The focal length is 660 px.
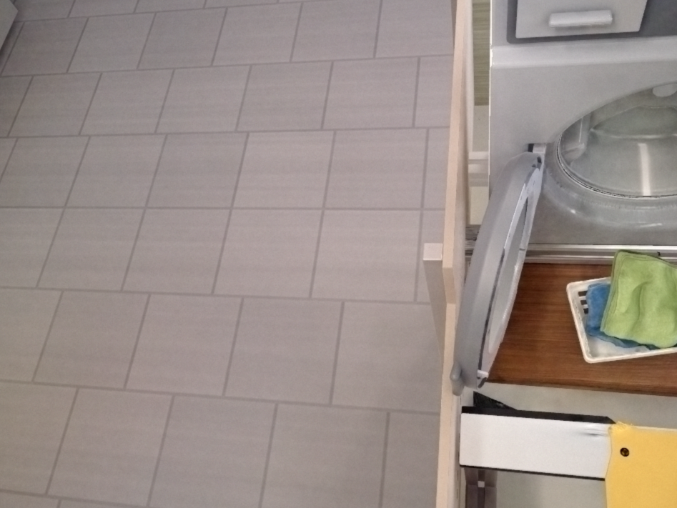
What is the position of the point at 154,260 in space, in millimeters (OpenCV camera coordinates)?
(-583, 20, 2095)

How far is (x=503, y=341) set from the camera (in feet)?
2.87

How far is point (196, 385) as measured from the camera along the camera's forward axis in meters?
1.87

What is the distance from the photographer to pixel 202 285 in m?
2.02

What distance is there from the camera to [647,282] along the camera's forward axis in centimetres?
76.9

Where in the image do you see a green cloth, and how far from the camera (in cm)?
(649, 294), 76.7 cm

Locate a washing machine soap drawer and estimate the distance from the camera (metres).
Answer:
(611, 12), 0.544 metres

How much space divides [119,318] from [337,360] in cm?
70.0

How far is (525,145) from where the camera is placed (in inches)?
27.64

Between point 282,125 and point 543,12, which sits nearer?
point 543,12

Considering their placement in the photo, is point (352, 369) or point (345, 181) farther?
point (345, 181)

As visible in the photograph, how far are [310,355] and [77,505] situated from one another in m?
0.74

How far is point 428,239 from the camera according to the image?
194.3cm

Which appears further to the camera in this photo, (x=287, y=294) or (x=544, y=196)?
(x=287, y=294)

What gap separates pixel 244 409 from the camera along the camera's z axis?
5.941 ft

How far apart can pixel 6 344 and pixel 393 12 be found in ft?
5.64

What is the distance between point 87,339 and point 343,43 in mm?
1328

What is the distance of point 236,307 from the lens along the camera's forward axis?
6.432 ft

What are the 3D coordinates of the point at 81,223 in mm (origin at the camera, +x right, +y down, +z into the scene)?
(-861, -101, 2219)

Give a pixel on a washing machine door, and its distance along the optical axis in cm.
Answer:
(508, 201), 58.2 cm
